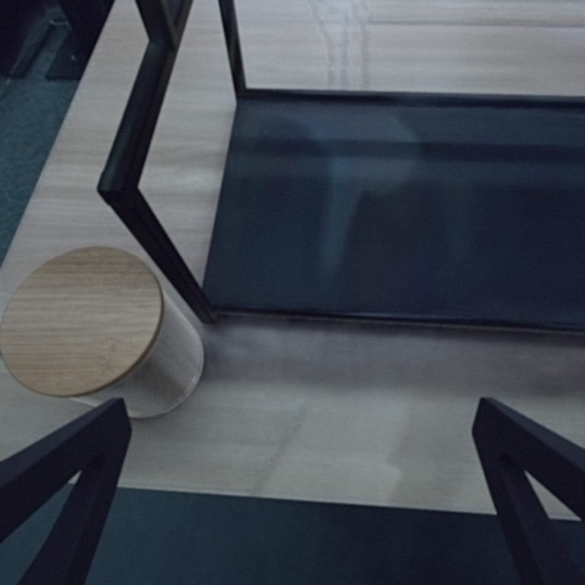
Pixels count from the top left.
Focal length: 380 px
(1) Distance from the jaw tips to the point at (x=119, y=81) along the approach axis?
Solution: around 13 in
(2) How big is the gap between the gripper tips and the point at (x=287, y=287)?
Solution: around 6 in
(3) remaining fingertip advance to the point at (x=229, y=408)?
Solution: around 3 in
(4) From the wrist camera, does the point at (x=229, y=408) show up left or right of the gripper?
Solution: left
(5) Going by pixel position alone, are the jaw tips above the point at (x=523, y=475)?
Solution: yes
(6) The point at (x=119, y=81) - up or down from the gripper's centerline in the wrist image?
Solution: up
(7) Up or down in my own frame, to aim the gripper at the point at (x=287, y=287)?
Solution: down
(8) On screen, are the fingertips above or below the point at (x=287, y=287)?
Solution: below
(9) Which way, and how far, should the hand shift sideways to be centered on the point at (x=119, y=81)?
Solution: left: 6 in
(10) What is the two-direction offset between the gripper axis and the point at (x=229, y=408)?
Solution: left: 2 in, down: 3 in
